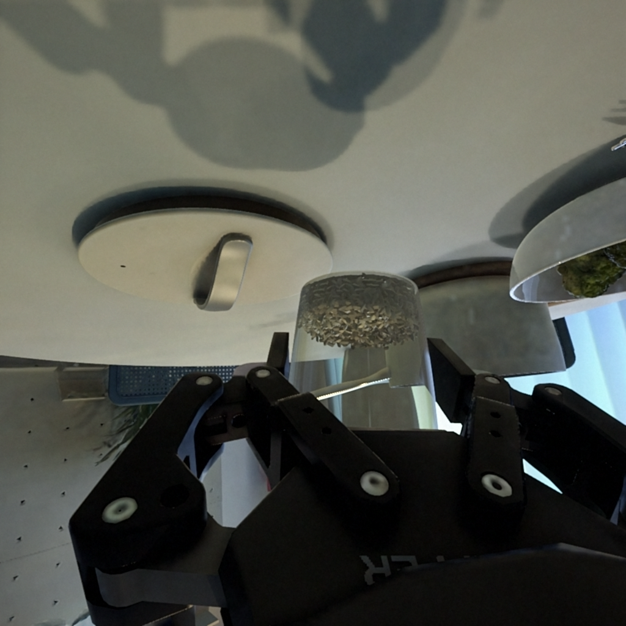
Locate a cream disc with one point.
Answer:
[171, 242]

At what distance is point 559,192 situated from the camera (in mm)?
254

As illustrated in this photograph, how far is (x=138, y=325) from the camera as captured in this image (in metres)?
0.51

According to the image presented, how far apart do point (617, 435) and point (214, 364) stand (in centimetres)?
97.3

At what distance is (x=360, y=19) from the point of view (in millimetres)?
126

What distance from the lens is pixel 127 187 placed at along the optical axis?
0.20m

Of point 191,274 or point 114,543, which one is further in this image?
point 191,274

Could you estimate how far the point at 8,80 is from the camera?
0.447ft

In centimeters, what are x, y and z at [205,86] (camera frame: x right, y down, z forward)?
(-4.5, -9.5, 14.6)

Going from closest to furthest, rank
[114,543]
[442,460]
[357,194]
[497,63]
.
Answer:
1. [114,543]
2. [442,460]
3. [497,63]
4. [357,194]

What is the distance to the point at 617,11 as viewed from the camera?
131 millimetres

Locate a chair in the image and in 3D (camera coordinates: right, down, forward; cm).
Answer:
(112, 386), at (-64.1, 23.4, 111.9)

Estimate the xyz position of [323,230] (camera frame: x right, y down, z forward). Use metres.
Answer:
(0.008, -0.066, 0.277)

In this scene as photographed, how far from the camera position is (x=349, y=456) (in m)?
0.08

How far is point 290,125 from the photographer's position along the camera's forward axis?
171 mm

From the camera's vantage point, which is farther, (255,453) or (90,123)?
(90,123)

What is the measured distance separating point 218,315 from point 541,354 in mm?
394

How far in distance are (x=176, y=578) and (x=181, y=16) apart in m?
0.16

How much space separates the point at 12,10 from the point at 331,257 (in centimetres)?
21.4
